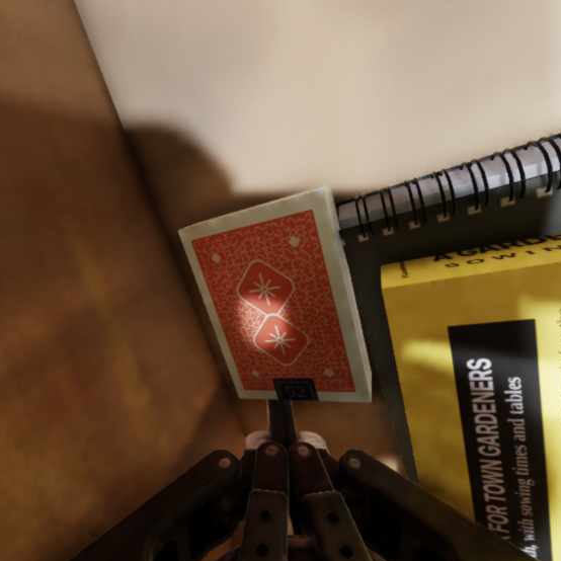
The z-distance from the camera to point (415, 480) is 5.8 inches.
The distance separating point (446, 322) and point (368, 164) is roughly 2.4 inches.
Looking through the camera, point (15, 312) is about 3.2 inches away.
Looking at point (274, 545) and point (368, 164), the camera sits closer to point (274, 545).
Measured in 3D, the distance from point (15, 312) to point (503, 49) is 6.5 inches.
